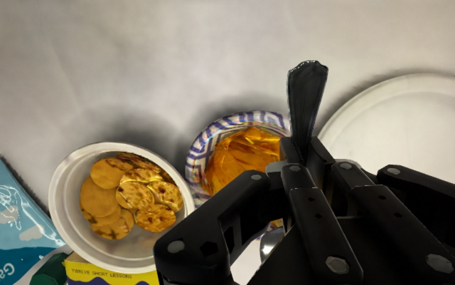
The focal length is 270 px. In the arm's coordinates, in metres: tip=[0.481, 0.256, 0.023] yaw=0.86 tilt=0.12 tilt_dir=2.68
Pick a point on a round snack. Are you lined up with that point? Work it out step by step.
Round snack: at (141, 192)
Going straight down, the gripper lands at: (276, 115)
Offset right in the picture ≈ -0.148 m
Offset up in the picture ≈ -0.080 m
Picture right, in the arm's axes = (cos(yaw), sin(yaw)) = (cos(0.86), sin(0.86)) = (0.652, 0.758)
Picture up, in the arm's axes = (-sin(yaw), cos(yaw)) = (-0.758, 0.652)
Move = offset right * picture right + offset up * picture up = -0.148 * (0.652, 0.758) + (-0.080) * (-0.758, 0.652) = (-0.036, -0.164) m
Target = tip + move = (0.481, 0.256) + (-0.036, -0.164) = (0.445, 0.092) m
Length of the move = sqrt((-0.036)^2 + (-0.164)^2) = 0.168 m
Lined up (within 0.02 m)? 0.168 >= 0.02, so no
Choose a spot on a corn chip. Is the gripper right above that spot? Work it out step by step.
Corn chip: at (249, 135)
Going straight down, the gripper lands at: (276, 115)
Offset right in the picture ≈ -0.027 m
Offset up in the picture ≈ -0.023 m
Picture right, in the arm's axes = (cos(yaw), sin(yaw)) = (cos(0.86), sin(0.86)) = (0.652, 0.758)
Picture up, in the arm's axes = (-sin(yaw), cos(yaw)) = (-0.758, 0.652)
Move = offset right * picture right + offset up * picture up = -0.027 * (0.652, 0.758) + (-0.023) * (-0.758, 0.652) = (0.000, -0.035) m
Target = tip + move = (0.481, 0.256) + (0.000, -0.035) = (0.481, 0.221) m
Length of the move = sqrt(0.000^2 + (-0.035)^2) = 0.035 m
Lined up (within 0.02 m)? 0.035 >= 0.02, so no
